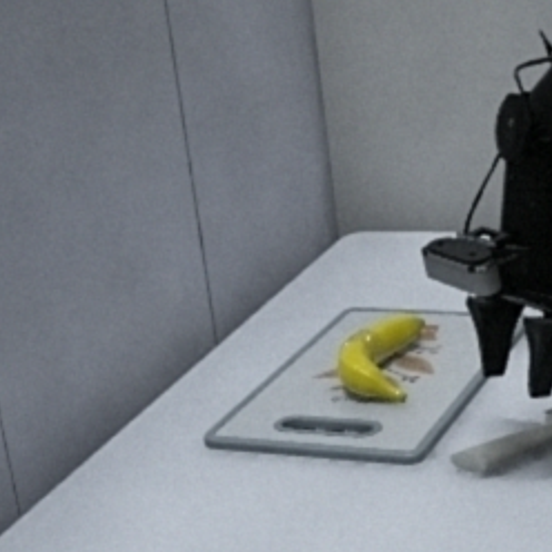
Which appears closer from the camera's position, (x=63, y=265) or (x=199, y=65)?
(x=63, y=265)

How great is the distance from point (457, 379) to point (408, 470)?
0.615ft

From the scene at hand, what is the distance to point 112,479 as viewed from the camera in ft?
4.602

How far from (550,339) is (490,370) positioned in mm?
82

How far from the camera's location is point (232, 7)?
179.2cm

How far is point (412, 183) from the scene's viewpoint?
2.043 metres

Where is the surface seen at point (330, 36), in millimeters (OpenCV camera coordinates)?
(74, -324, 2019)

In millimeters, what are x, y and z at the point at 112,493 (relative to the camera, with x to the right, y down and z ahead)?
(-150, 200, 1375)

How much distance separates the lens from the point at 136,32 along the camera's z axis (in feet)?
5.195

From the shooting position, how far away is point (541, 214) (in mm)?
1240

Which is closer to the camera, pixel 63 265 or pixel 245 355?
pixel 63 265

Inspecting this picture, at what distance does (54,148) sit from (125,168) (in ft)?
0.444

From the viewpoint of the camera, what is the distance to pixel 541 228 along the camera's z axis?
4.074ft

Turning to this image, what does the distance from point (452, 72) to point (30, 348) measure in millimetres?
803

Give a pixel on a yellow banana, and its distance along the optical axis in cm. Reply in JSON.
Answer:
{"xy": [370, 383], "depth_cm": 145.9}

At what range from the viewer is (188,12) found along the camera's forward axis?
168.8cm

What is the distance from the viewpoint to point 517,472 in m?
1.304
